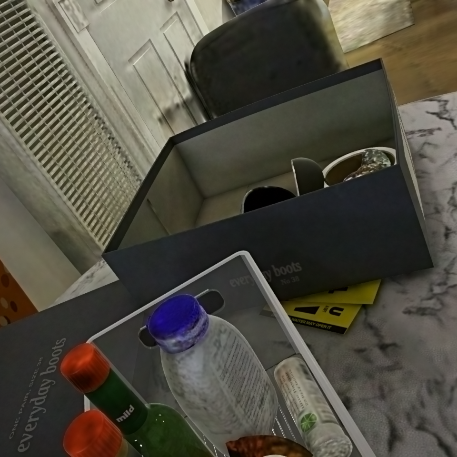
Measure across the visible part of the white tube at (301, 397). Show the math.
Physical size ≈ 2.8 cm
Endpoints: (287, 405), (319, 389)
Size in the image = √((319 - 287)² + (405 - 389)²) = 36 px
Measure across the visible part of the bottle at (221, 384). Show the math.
Physical size ≈ 7.3 cm
Endpoints: (182, 409), (259, 361)
Size in the image = √((259 - 182)² + (409 - 361)²) = 91 px
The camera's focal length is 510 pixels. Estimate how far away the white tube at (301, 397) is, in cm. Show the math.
Depth = focal length × physical size / size in the image = 510 × 2.8 / 36 = 39.7 cm
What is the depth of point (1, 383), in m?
0.598
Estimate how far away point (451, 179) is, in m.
0.561
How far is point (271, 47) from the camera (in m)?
1.519
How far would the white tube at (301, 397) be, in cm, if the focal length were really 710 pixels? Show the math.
Depth = focal length × physical size / size in the image = 710 × 2.8 / 36 = 55.2 cm
